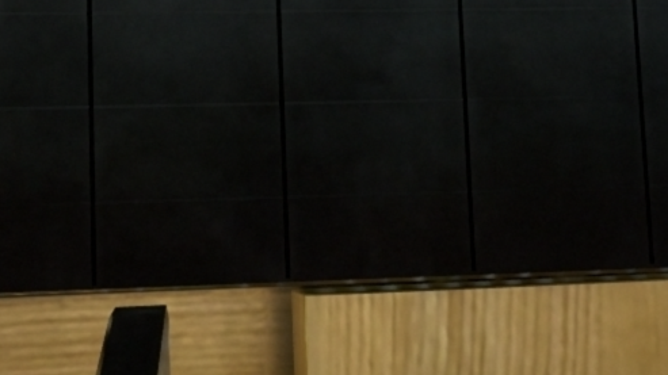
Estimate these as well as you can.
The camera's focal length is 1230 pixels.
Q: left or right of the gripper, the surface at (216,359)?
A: Left.
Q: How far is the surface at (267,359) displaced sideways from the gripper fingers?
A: 2.4 centimetres to the left.
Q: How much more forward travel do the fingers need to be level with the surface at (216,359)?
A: ~15.4 centimetres.
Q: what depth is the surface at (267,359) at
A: ~34.1 centimetres.
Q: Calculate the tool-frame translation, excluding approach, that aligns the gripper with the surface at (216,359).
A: 3.9 centimetres to the left / 8.7 centimetres down.
